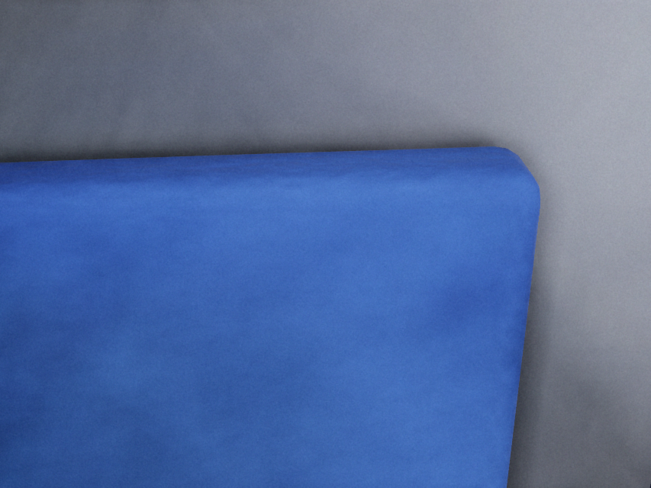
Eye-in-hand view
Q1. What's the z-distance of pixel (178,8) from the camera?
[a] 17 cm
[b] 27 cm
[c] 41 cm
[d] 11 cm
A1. d

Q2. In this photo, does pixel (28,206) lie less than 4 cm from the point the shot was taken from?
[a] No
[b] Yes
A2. a

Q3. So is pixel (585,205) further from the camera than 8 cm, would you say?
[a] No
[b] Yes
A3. b

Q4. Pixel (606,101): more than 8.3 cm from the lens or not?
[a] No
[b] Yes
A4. b

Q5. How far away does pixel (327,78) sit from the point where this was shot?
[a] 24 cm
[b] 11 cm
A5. b

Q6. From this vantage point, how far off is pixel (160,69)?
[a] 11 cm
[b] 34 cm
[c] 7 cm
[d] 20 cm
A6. a

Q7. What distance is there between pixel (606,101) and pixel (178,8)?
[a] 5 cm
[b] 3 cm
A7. a

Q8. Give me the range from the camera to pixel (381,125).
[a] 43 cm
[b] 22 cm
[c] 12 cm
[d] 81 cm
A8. c

